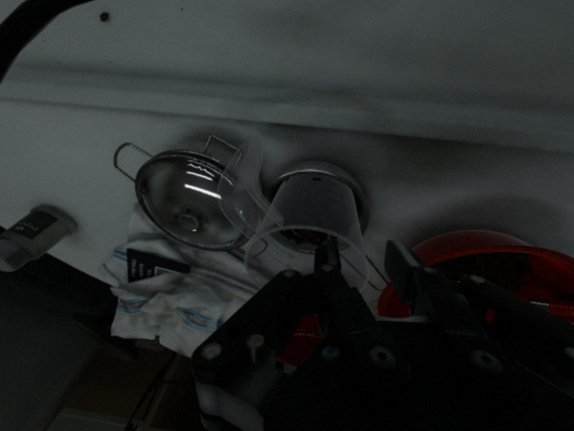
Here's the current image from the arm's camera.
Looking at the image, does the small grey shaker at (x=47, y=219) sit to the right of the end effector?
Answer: No.
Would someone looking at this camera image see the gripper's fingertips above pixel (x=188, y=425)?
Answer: Yes.
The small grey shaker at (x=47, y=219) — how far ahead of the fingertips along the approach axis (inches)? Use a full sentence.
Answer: Along the tool axis, the small grey shaker at (x=47, y=219) sits beyond the tool tip by 3.8 in.
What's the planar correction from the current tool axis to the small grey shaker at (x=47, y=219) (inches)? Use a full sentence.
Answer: The alignment correction needed for the small grey shaker at (x=47, y=219) in the gripper's frame is 12.8 in to the left and 0.6 in down.
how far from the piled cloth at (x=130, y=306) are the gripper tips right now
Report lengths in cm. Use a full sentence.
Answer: The piled cloth at (x=130, y=306) is located 28.2 cm from the end effector's fingertips.
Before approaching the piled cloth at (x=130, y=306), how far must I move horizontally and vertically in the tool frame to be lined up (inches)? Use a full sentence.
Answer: Aligning the claw with the piled cloth at (x=130, y=306) in the gripper's own frame takes 9.6 in to the left and 4.5 in down.
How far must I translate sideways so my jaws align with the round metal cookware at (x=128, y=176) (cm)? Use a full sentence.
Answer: The off-center distance of the round metal cookware at (x=128, y=176) from the gripper centerline is 17.3 cm to the left.
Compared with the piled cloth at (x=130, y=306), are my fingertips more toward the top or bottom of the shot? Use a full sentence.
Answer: The fingertips are closer to the top edge than the piled cloth at (x=130, y=306).
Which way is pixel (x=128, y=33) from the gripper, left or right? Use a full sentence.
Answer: To center on pixel (x=128, y=33), the arm must translate left.
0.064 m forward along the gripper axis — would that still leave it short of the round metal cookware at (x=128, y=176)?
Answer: No.
